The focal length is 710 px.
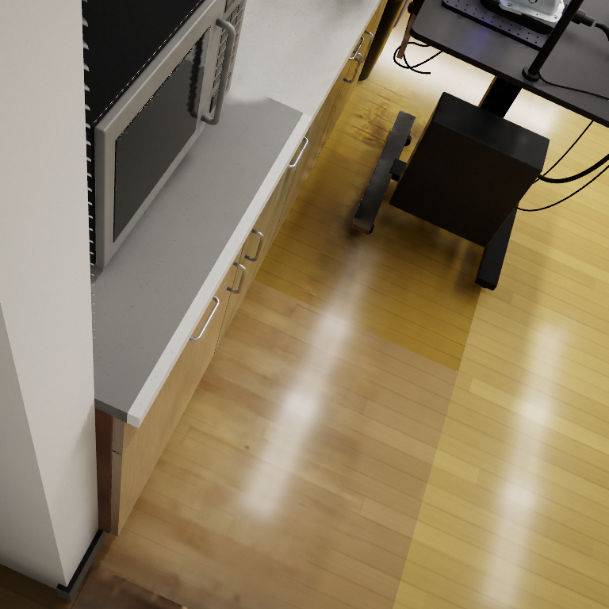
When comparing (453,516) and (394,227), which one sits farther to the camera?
(394,227)

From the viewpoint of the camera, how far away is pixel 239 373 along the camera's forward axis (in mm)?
2080

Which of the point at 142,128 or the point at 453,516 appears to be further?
the point at 453,516

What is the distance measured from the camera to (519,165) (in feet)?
6.915

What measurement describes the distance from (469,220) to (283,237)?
0.614 metres

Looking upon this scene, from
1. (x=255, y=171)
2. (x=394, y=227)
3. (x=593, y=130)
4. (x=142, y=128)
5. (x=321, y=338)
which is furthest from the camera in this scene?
(x=593, y=130)

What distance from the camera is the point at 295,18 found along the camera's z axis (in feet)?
5.390

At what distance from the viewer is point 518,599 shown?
192.0 centimetres

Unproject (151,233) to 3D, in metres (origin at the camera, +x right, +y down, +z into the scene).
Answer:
(-0.266, -0.123, 1.237)

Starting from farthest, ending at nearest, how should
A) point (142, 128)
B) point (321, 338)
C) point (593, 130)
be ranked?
point (593, 130) → point (321, 338) → point (142, 128)

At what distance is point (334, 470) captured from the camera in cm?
199.1

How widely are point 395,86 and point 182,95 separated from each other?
6.438 feet

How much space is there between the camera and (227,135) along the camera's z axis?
1.401m

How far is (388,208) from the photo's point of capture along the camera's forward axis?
2.563 meters

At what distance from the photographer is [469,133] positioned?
6.915ft

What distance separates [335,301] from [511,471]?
74.0 cm

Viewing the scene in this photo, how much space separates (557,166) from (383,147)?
0.753 meters

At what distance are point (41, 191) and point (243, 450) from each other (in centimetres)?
147.2

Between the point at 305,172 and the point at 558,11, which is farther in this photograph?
the point at 305,172

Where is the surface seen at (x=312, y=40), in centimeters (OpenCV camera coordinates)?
(1.7, -59.9, 161.6)

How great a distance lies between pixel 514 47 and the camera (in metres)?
1.849

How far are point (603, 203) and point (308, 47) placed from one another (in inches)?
68.12

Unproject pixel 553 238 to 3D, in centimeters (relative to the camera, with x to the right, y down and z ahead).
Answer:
(93.6, -24.9, 267.8)
